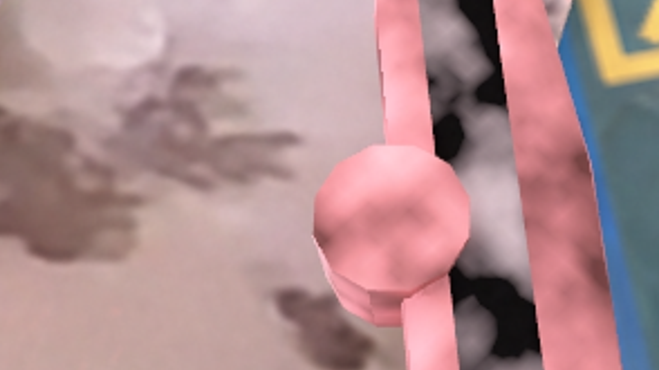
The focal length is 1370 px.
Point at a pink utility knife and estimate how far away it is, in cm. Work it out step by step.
Location: (478, 292)
Opposite edges: (316, 193), (587, 152)
Apparent span = sqrt((587 - 316)^2 + (193 - 152)^2) = 274 px
Real span: about 2.8 cm
Distance = focal length * real span / apparent span = 1370 * 2.8 / 274 = 14.0 cm
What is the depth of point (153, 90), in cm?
25.2
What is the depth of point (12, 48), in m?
0.257
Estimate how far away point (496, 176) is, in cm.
13.9
